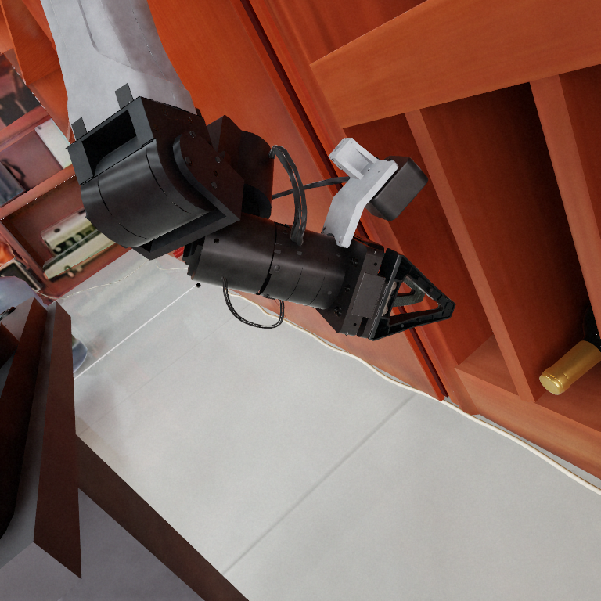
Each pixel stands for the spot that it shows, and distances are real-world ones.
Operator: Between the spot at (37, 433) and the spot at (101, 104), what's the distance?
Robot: 212 mm.
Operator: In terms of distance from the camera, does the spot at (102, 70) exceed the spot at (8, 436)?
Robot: Yes.
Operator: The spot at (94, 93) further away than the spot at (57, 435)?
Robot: Yes.
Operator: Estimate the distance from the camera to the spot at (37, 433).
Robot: 115 mm.
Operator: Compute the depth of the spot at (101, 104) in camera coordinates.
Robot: 263 mm.
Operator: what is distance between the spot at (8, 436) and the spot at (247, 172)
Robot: 271 mm.
